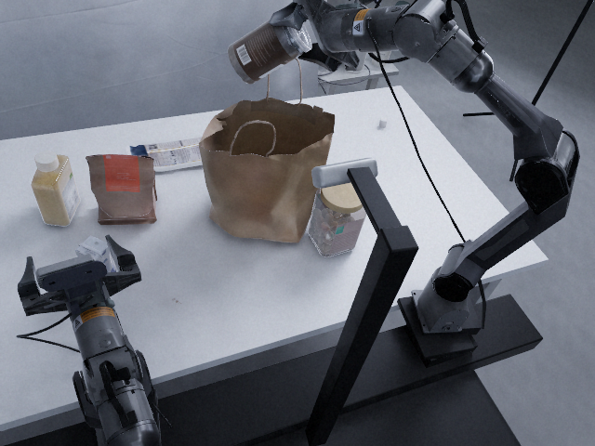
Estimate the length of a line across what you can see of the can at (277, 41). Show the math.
Real size ~ 13.3 cm
Opposite edges: (233, 68), (304, 26)
Apparent size = sqrt((304 - 233)**2 + (68 - 26)**2) = 82 px
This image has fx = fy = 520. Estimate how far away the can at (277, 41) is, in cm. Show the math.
Distance from the camera = focal length * real size / apparent size = 520 * 13.3 / 82 = 84.3 cm
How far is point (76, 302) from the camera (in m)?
0.671
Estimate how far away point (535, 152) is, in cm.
67.1
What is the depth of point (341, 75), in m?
1.853
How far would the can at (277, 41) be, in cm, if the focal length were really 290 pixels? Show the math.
Distance from the camera = focal length * real size / apparent size = 290 * 13.3 / 82 = 47.0 cm
